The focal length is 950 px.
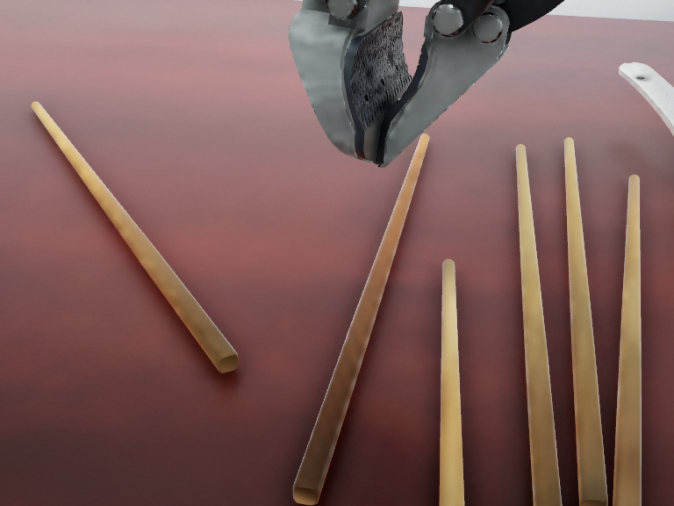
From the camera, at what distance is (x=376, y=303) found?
310 millimetres

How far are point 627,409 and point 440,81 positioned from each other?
104 millimetres

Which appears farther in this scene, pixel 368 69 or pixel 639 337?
pixel 639 337

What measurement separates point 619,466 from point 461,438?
0.04 meters

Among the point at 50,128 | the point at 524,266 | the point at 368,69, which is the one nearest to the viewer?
the point at 368,69

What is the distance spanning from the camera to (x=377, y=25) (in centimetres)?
25.7

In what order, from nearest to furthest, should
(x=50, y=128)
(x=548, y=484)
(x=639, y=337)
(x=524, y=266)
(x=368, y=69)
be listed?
(x=548, y=484) < (x=368, y=69) < (x=639, y=337) < (x=524, y=266) < (x=50, y=128)

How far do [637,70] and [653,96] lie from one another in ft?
0.09

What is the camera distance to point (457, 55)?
0.815 feet

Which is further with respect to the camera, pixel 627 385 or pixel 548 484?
pixel 627 385

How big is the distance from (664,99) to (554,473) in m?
0.26

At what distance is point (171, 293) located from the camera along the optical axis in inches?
12.26

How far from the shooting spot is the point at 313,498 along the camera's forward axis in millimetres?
235

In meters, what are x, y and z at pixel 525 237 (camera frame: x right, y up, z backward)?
(0.070, 0.006, -0.351)

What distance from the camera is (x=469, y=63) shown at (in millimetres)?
248

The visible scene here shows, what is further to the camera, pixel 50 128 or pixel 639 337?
pixel 50 128

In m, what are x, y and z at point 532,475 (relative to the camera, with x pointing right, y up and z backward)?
(0.050, -0.057, -0.243)

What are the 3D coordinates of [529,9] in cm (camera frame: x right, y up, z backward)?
(4.9, 6.2, -24.2)

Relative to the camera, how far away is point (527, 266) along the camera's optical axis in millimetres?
332

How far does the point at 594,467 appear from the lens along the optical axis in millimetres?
241

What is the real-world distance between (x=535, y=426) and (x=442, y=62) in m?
0.10

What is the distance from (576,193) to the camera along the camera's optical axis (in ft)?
1.26
